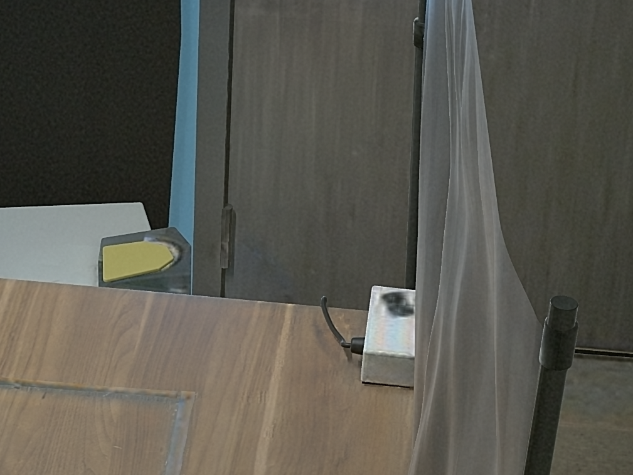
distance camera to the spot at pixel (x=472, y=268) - 7.5 feet.
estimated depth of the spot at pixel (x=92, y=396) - 10.3 feet.
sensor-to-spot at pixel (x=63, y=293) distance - 10.8 feet.
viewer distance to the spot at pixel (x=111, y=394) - 10.3 feet.
